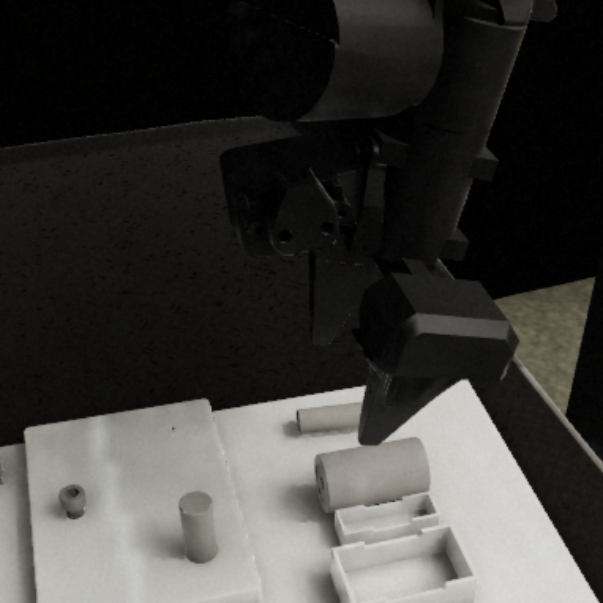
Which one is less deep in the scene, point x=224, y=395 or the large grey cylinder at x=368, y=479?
The large grey cylinder at x=368, y=479.

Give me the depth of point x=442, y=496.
55.3 centimetres.

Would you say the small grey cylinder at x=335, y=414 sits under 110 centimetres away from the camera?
Yes.

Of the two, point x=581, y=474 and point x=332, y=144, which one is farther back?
Point x=581, y=474.

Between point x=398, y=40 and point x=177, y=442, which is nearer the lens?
Point x=398, y=40.

